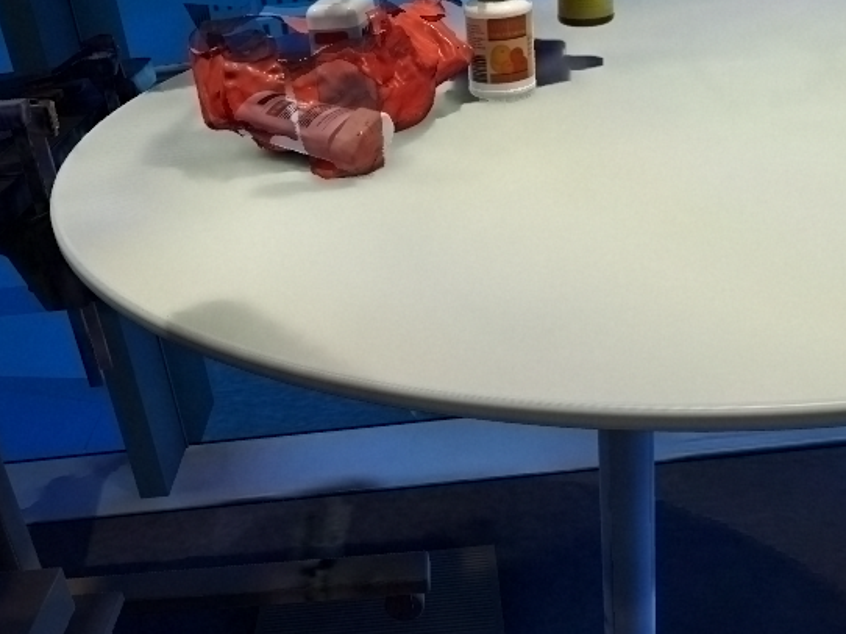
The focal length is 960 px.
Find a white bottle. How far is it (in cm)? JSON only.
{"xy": [500, 30], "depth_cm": 75.3}
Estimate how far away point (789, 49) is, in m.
0.832
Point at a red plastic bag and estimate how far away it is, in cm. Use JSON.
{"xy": [400, 77], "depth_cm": 68.7}
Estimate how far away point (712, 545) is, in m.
1.758
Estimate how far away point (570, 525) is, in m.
1.852
